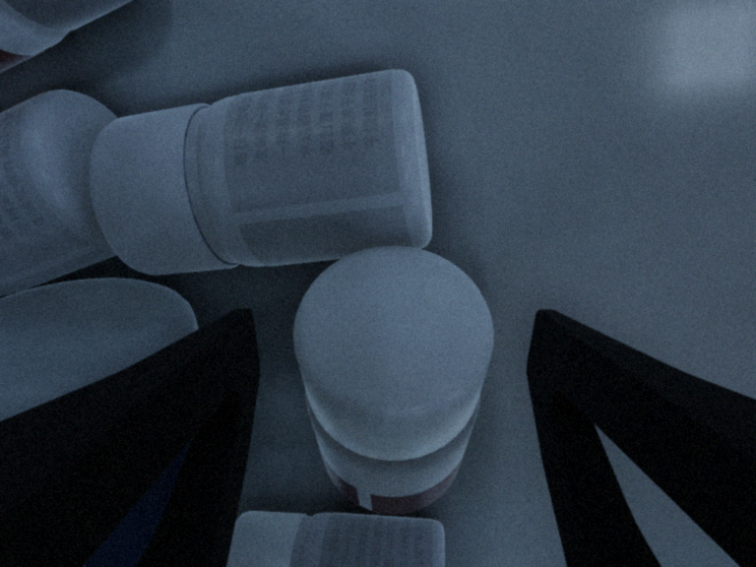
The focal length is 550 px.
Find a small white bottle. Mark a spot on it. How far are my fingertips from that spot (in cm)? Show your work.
Where the fingertips would meet: pixel (393, 338), depth ≈ 10.0 cm
Small white bottle: pixel (333, 170), depth ≈ 8.2 cm
Forward = object depth - fingertip depth = 8.2 - 10.0 = -1.8 cm
Right of the fingertips ≈ -0.9 cm
Down from the fingertips ≈ -2.7 cm
Straight-line distance = √(forward² + right² + down²) = √((-1.8)² + (-0.9)² + (-2.7)²) = 3.4 cm
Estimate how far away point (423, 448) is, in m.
0.083
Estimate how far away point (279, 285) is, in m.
0.125
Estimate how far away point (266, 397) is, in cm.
13.9
